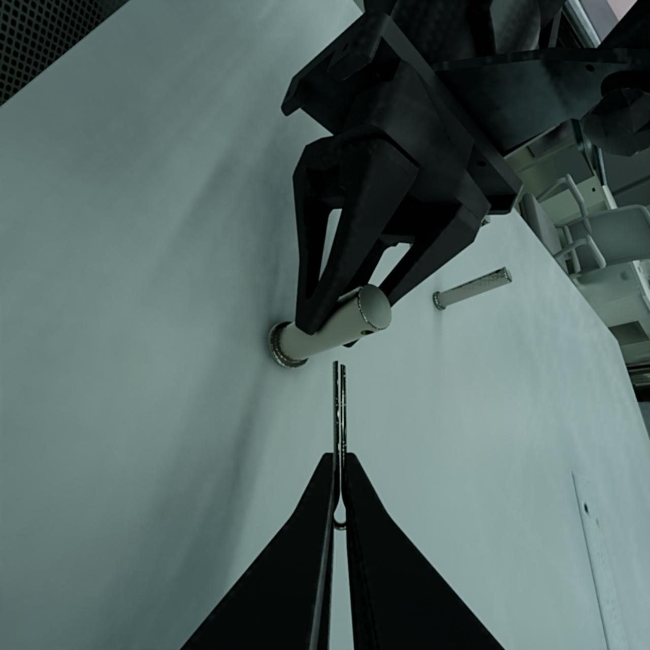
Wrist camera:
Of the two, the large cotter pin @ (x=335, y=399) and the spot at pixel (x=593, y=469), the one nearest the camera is the large cotter pin @ (x=335, y=399).
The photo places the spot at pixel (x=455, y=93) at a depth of 11.2 cm.
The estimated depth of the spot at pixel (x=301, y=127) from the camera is 24.7 cm.
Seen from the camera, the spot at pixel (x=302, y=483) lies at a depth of 16.0 cm.
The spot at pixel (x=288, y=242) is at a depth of 20.2 cm.
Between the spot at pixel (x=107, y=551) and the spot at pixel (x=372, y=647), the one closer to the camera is the spot at pixel (x=372, y=647).
